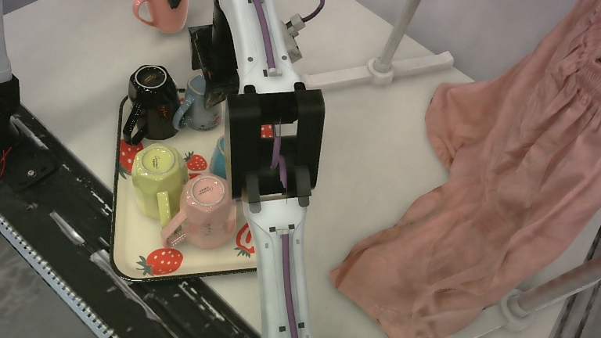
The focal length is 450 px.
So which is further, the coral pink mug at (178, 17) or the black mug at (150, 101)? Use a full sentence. In this photo, of the coral pink mug at (178, 17) and the black mug at (150, 101), the more distant one is the coral pink mug.
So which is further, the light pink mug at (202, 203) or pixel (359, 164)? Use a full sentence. In this photo, of the light pink mug at (202, 203) and pixel (359, 164), the more distant one is pixel (359, 164).
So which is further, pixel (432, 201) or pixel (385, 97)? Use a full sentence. In this photo, of pixel (432, 201) and pixel (385, 97), the more distant one is pixel (385, 97).
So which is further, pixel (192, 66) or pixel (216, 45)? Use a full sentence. In this photo, of pixel (192, 66) and pixel (216, 45), the more distant one is pixel (192, 66).
